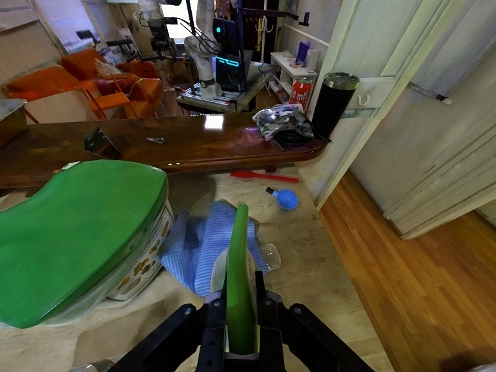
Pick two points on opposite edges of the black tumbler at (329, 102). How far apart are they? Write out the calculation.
Real size ~ 8.5 cm
Edge pixels: (317, 97), (344, 110)
Size in pixels = sqrt((344 - 317)**2 + (110 - 97)**2) = 30 px
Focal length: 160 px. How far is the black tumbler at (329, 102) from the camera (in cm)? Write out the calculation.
Depth = focal length * real size / size in pixels = 160 * 8.5 / 30 = 45.3 cm
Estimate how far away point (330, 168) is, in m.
0.871
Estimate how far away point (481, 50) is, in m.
0.884
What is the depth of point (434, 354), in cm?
96.9
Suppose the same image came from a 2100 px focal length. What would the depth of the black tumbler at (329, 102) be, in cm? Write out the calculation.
Depth = focal length * real size / size in pixels = 2100 * 8.5 / 30 = 595.0 cm
